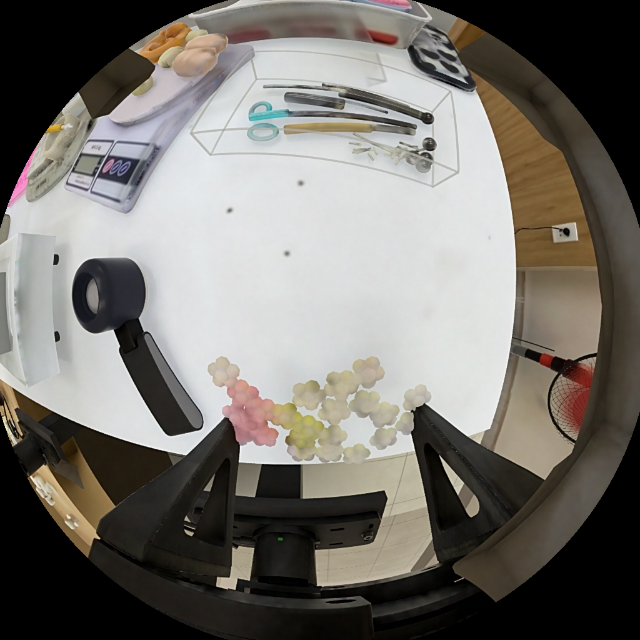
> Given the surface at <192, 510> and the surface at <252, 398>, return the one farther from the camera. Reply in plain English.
Of the pair the surface at <192, 510> and the surface at <252, 398>, the one farther out is the surface at <192, 510>.
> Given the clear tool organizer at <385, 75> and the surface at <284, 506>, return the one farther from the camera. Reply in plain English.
Of the pair the clear tool organizer at <385, 75> and the surface at <284, 506>, the one farther out is the surface at <284, 506>.
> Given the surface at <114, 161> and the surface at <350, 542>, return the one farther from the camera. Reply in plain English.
Of the pair the surface at <114, 161> and the surface at <350, 542>, the one farther out is the surface at <350, 542>.
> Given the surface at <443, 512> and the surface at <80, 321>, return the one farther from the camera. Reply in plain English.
Of the pair the surface at <443, 512> and the surface at <80, 321>, the one farther out is the surface at <80, 321>.
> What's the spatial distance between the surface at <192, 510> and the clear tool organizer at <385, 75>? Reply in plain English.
The distance separating the surface at <192, 510> and the clear tool organizer at <385, 75> is roughly 450 mm.
